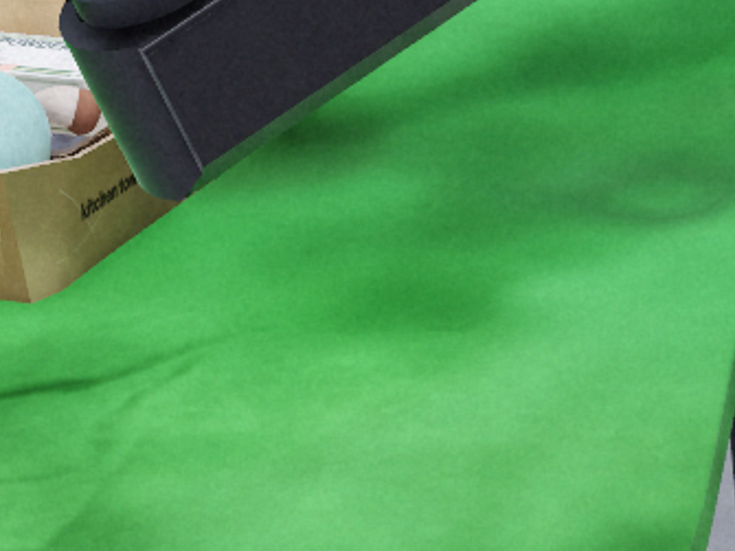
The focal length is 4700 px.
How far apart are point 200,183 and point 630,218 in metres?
0.615

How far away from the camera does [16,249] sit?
105.02 inches

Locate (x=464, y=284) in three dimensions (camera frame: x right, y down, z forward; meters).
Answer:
(0.054, 0.005, 2.624)

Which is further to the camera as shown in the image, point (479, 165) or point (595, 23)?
point (595, 23)

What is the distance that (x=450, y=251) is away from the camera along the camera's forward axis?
8.762ft

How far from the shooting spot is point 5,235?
266.8 centimetres

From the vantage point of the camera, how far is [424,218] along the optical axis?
2.721 metres

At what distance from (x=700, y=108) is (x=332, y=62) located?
757 mm

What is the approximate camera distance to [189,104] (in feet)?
6.818

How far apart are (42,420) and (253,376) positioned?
11.6cm

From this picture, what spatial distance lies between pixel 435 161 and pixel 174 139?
0.720 meters

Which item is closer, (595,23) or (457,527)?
(457,527)

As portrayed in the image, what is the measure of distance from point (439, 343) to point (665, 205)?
207 mm

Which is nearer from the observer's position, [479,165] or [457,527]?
[457,527]

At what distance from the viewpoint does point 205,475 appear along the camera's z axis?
244.8 cm

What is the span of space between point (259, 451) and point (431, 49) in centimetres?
57.5

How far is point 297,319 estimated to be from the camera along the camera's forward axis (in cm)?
261.0

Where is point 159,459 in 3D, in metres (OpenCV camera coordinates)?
(-0.110, 0.097, 2.472)

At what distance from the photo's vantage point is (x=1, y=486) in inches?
97.19

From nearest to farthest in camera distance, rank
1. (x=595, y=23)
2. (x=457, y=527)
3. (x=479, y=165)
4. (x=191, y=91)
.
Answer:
(x=191, y=91) < (x=457, y=527) < (x=479, y=165) < (x=595, y=23)

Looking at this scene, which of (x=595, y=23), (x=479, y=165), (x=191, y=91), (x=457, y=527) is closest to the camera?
(x=191, y=91)

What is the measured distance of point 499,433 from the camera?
8.028 ft

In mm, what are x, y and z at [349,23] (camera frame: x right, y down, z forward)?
(-8, -113, 2103)
